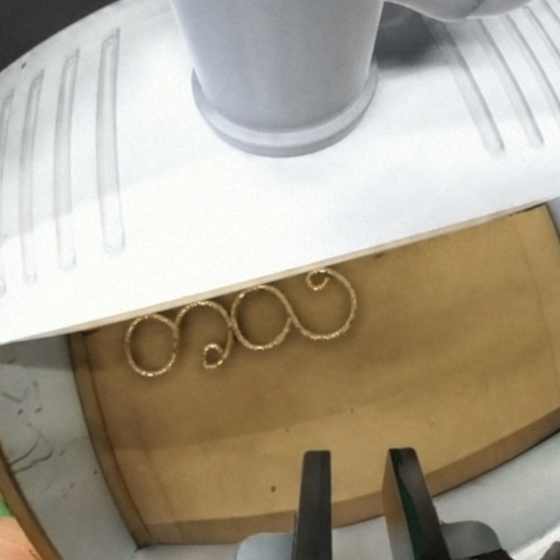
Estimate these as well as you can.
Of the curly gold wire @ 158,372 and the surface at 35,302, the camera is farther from the curly gold wire @ 158,372.
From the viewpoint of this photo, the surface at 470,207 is 72mm away.
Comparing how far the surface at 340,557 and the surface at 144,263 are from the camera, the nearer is the surface at 144,263.
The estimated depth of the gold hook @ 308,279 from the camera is 172mm.
